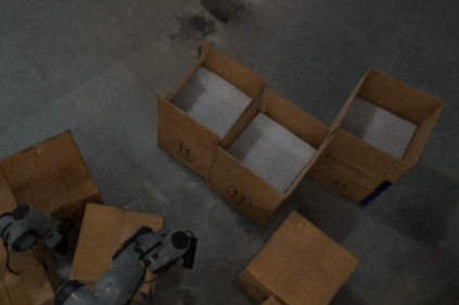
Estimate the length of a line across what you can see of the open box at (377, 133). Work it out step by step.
Real size ≈ 56.5 cm
Endpoints: (346, 197), (403, 82)
Size in the image = √((403 − 346)² + (197 − 82)²) = 128 px
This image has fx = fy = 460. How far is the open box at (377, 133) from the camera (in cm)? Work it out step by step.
Distance from the camera = focal length × real size / size in the image = 460 × 56.5 / 128 = 203.0 cm
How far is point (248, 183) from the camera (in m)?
1.93
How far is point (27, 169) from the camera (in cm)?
200.3
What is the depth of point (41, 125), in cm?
241.9
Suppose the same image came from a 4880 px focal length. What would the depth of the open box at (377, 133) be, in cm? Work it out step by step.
Distance from the camera = focal length × real size / size in the image = 4880 × 56.5 / 128 = 2154.1 cm
